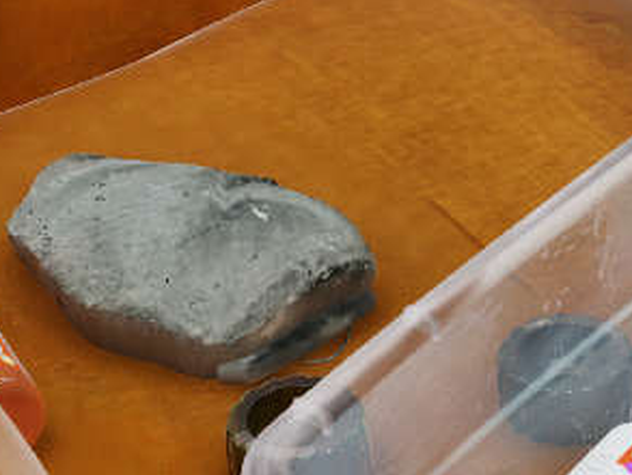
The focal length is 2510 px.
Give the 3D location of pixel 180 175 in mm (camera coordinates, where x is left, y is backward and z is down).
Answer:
(63, -1165, -29)

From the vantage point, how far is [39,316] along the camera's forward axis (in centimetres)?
117.7

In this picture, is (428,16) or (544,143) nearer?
(544,143)

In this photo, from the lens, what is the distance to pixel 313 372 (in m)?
1.12

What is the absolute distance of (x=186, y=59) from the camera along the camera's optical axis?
53.60 inches

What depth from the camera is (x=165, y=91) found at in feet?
4.38

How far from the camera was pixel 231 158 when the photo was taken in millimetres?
1270

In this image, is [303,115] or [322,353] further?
[303,115]

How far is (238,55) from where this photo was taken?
4.454 ft

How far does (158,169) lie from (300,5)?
24.9 cm

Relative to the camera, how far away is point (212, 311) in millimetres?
1113

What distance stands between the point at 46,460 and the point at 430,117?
0.993 ft

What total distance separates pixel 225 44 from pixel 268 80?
53 mm

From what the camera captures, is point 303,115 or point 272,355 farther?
point 303,115

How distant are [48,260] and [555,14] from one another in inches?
14.18

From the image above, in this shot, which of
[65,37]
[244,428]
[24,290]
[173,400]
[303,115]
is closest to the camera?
[244,428]

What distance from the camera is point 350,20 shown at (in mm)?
1376

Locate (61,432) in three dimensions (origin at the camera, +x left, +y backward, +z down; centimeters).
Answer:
(11.2, -111.0, 8.6)

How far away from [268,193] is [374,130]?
14.6 cm

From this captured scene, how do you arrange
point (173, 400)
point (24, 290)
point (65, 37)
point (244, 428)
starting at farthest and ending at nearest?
point (65, 37) → point (24, 290) → point (173, 400) → point (244, 428)

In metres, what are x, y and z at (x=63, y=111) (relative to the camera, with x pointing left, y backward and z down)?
(0.134, -1.331, -0.067)

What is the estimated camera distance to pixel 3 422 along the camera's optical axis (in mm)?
868

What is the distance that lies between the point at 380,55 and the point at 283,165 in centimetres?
11.1
